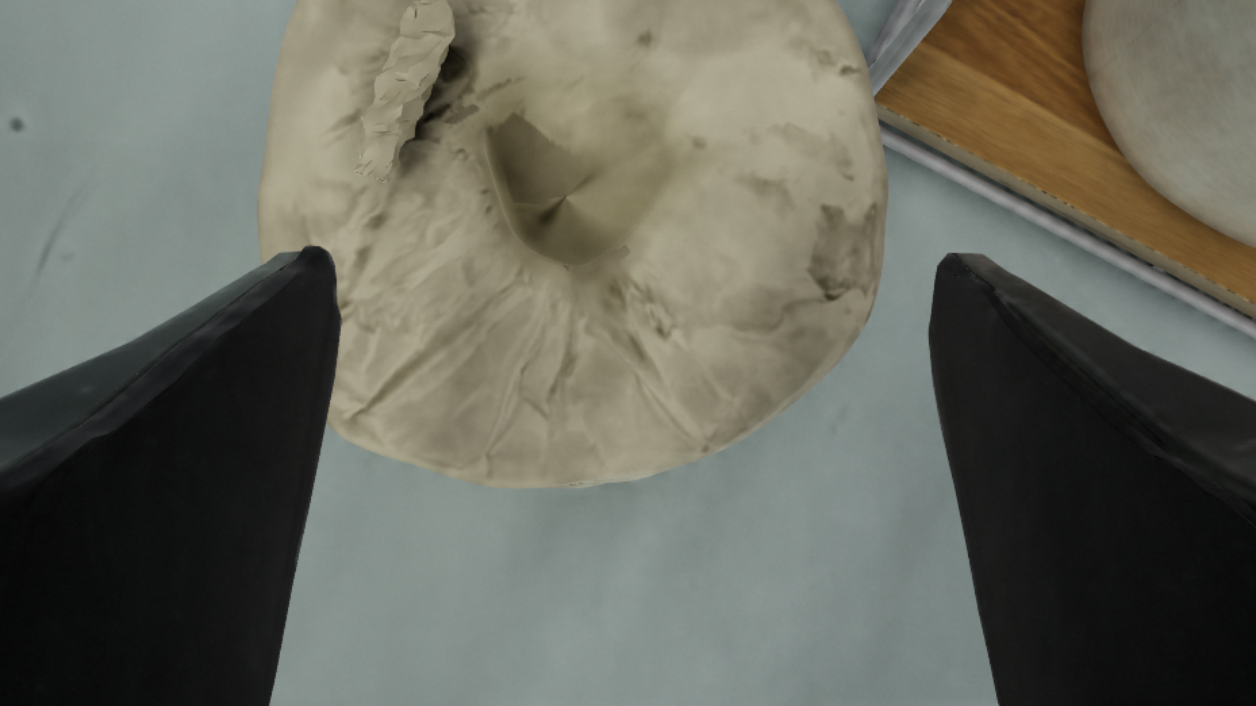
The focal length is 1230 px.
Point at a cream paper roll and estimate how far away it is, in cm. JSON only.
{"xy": [567, 187], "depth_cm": 23.8}
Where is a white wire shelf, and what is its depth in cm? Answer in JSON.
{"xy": [905, 35], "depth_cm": 27.0}
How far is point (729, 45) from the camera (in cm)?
21.1
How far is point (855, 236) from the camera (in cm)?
20.8
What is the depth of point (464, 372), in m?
0.208
